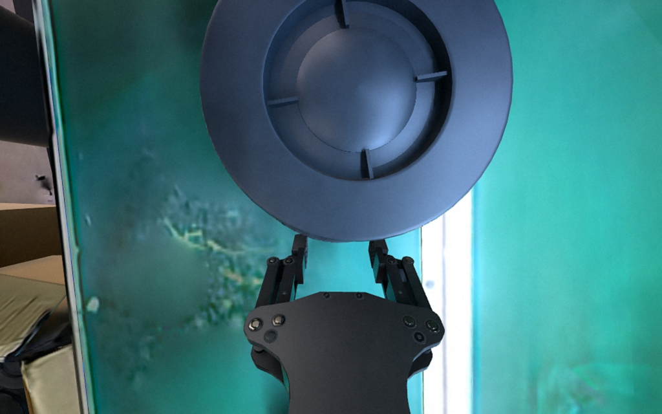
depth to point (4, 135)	24.5 centimetres.
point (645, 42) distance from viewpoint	22.2 centimetres.
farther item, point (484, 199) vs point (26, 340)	Point (26, 340).
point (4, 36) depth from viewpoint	21.0 centimetres.
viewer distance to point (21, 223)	76.5 centimetres.
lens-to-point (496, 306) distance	23.8 centimetres.
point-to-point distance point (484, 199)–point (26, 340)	51.3 centimetres.
